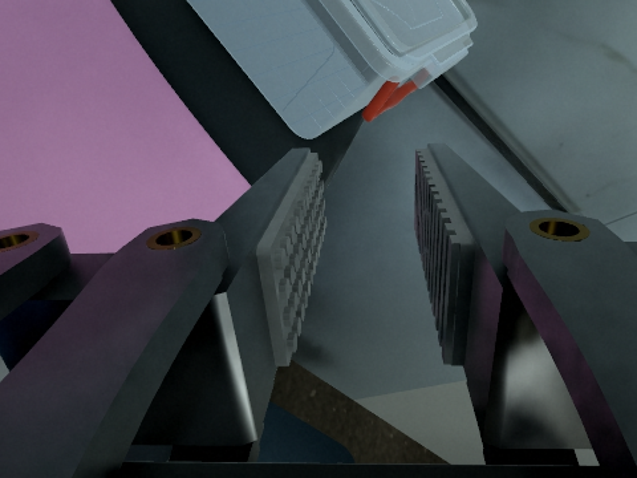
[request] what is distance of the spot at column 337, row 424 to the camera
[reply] It's roughly 1151 mm from the lens.
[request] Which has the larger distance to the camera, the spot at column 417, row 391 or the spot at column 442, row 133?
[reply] The spot at column 417, row 391, by depth.
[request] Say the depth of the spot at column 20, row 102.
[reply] Close to 175 mm.
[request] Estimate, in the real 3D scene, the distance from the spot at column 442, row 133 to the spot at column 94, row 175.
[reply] Straight line: 412 mm.
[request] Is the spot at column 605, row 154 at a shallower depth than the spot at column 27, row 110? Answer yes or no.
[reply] no
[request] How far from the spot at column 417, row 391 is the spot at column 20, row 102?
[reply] ~1025 mm
